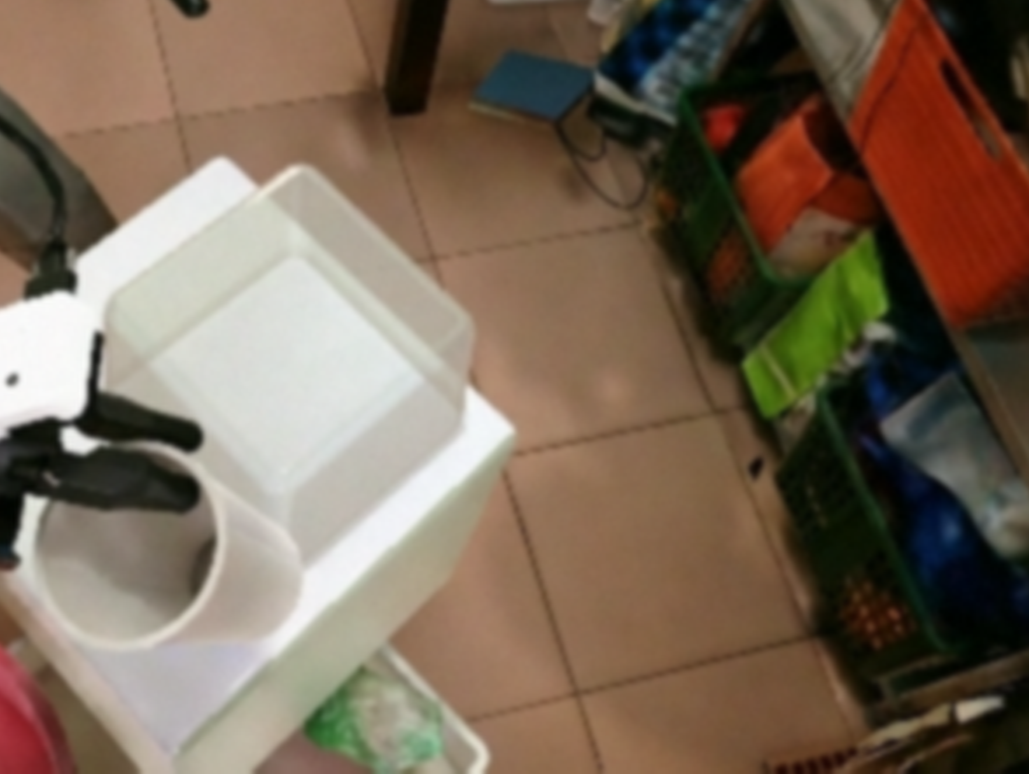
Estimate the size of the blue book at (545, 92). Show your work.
Physical span ≈ 14.1 cm
Opposite edges: (486, 78), (580, 101)
Apparent span = sqrt((580 - 486)^2 + (101 - 78)^2) = 97 px
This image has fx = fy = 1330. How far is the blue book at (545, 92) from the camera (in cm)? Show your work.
Depth = focal length * physical span / apparent span = 1330 * 14.1 / 97 = 193.3 cm
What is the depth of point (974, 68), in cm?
117.7
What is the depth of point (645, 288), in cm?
182.6
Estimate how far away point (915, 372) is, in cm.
139.3
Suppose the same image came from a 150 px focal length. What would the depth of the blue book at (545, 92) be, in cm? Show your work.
Depth = focal length * physical span / apparent span = 150 * 14.1 / 97 = 21.8 cm
